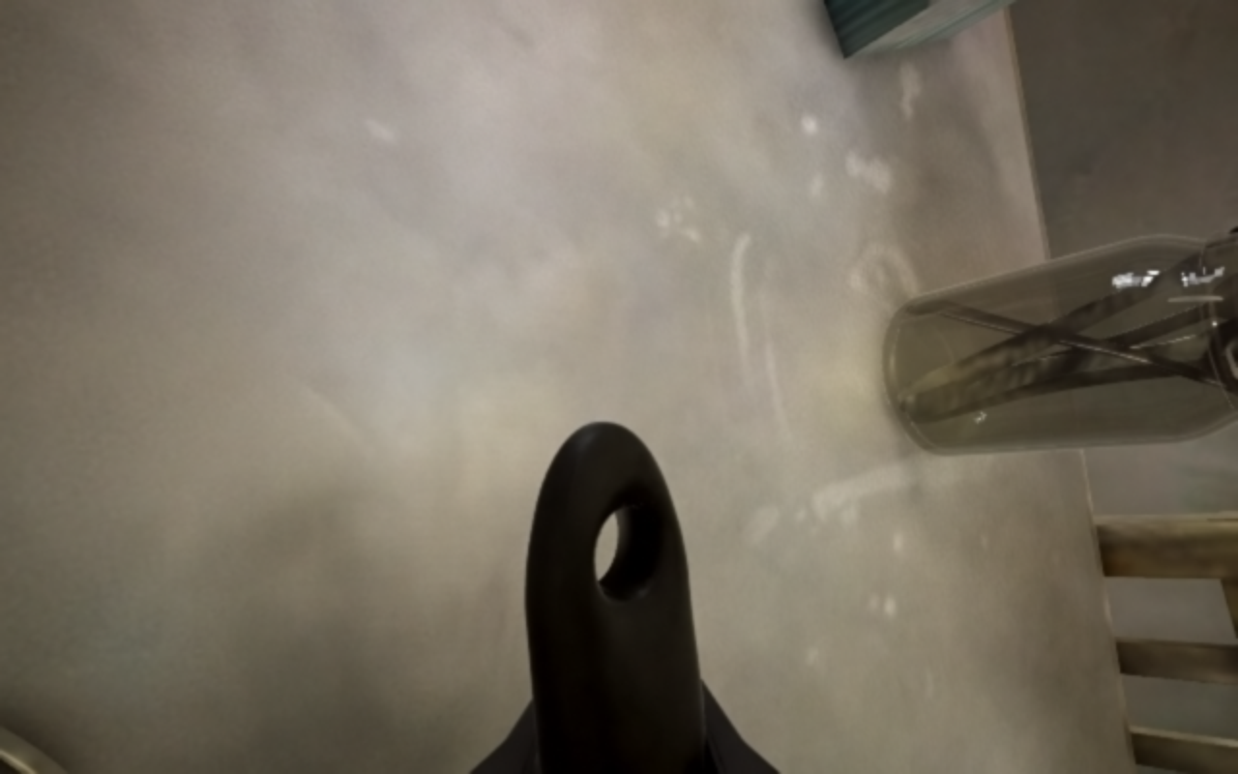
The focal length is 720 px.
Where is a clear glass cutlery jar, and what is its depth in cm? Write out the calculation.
Pixel: (948, 349)
Edges: (1056, 259), (1069, 450)
Size in the image = sqrt((1069 - 1056)^2 + (450 - 259)^2) = 191 px
Physical size: about 7.5 cm
Distance = focal length * physical size / size in the image = 720 * 7.5 / 191 = 28.3 cm
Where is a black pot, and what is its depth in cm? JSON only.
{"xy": [602, 703], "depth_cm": 11.7}
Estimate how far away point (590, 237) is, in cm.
24.6
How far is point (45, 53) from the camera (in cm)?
16.5
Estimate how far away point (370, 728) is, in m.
0.18
